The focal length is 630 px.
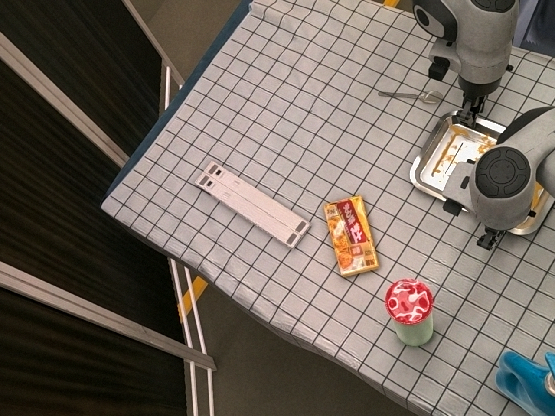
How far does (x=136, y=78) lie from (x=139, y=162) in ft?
2.026

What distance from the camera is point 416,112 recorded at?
4.211 ft

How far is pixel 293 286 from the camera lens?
1.211 meters

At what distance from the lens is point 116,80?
178.7 cm

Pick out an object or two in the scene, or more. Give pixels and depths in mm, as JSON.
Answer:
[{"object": "clear grey spoon", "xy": [435, 95], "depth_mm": 1279}, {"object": "blue pump bottle", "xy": [536, 397], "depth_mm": 856}, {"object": "long flat white block", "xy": [260, 215], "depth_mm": 1267}]

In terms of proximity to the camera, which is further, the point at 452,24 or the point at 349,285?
the point at 349,285

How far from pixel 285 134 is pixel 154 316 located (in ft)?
2.033

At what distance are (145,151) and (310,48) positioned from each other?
1.438 feet

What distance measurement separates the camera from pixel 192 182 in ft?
4.425

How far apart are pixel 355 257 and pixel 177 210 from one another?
402mm

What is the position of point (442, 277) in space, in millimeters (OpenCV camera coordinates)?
(303, 126, 1146)

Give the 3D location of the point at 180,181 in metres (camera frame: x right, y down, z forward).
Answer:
(-0.211, -0.058, 1.360)

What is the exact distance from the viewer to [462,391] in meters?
1.063

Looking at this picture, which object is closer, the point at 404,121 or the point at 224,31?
the point at 404,121

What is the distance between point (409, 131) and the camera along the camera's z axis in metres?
1.272

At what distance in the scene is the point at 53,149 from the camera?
4.520 ft

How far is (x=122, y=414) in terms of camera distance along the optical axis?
4.340ft

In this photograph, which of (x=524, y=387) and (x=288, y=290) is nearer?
(x=524, y=387)
